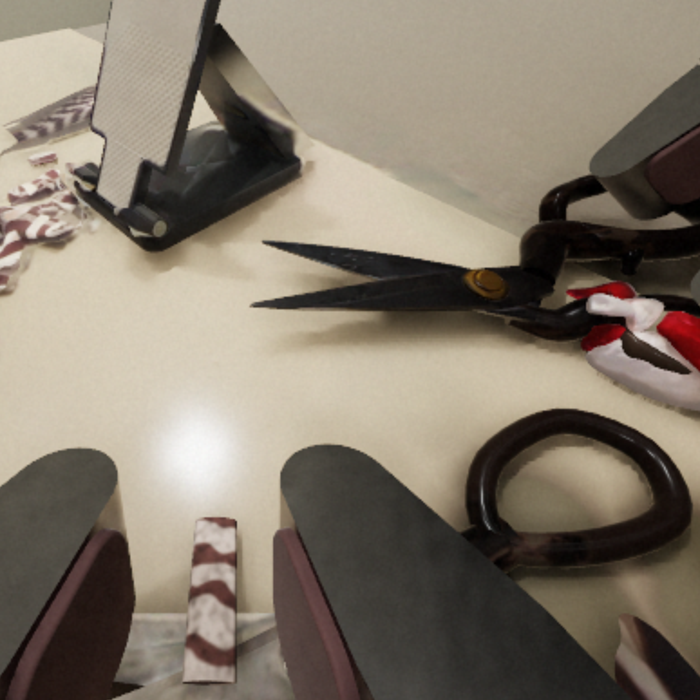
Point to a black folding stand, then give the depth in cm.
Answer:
[172,185], 21.1 cm

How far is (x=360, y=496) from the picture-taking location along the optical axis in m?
0.089

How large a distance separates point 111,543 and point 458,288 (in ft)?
0.492

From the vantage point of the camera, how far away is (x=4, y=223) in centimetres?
16.8

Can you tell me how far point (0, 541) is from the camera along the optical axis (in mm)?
67

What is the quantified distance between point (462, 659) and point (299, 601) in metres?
0.022

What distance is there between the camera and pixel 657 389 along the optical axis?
0.190 m

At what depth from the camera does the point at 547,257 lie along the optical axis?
0.205m

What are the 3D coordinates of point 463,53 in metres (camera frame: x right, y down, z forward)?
(0.097, -0.293, 0.435)

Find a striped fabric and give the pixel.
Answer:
(78,104)

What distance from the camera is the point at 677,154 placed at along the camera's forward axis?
206mm

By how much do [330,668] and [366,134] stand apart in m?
0.303

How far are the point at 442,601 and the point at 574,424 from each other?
10.9 centimetres

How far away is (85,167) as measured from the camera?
196 mm

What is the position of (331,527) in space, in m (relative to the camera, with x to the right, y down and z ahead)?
(-0.006, 0.027, 0.083)

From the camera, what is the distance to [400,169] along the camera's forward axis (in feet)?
0.912
